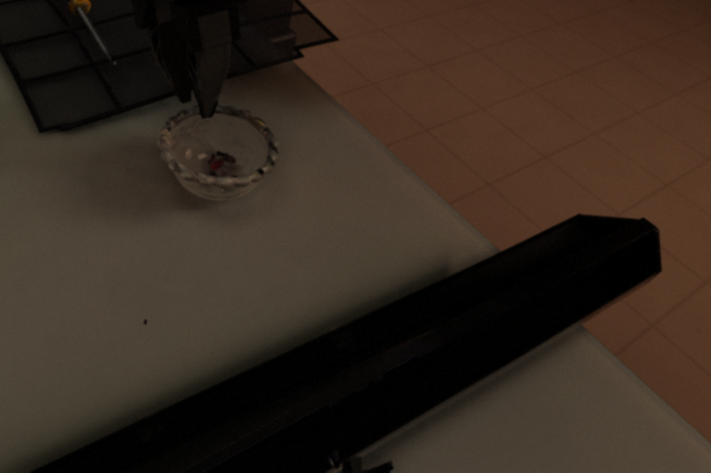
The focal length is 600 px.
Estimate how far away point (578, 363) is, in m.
0.387
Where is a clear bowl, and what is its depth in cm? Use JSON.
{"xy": [236, 136], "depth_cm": 47.8}
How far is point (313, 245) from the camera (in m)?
0.430
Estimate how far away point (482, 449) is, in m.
0.339
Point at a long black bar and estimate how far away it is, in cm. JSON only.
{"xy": [295, 416], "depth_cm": 29.1}
